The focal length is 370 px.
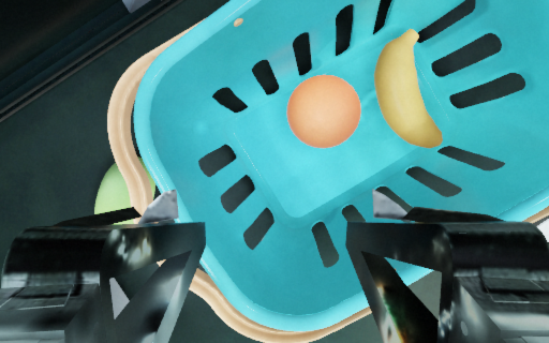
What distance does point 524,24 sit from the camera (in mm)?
212

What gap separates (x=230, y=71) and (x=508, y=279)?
0.196m

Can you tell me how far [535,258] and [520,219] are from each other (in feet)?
0.491

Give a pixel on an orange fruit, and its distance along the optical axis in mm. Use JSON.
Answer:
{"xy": [327, 103], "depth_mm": 271}

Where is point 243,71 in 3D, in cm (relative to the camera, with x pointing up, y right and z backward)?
(6.5, -2.0, -24.0)

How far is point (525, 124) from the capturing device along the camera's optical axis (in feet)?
0.802

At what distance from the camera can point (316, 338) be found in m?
0.221

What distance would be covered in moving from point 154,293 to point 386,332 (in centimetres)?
6.7

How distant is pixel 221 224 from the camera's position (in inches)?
9.41

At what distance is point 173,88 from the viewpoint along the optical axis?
0.216 meters

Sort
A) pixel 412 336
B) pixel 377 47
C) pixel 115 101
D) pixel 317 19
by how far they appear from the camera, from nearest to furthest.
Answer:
pixel 412 336
pixel 115 101
pixel 317 19
pixel 377 47

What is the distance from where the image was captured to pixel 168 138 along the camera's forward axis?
227mm

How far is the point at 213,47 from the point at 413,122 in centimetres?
16.9

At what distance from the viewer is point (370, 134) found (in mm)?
325

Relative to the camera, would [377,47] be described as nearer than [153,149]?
No

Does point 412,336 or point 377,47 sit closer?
point 412,336

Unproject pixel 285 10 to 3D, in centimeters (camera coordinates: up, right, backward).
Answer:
(9.3, 0.6, -21.3)

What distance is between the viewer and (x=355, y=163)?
328 millimetres

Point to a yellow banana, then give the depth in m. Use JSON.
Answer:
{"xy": [405, 91], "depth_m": 0.288}
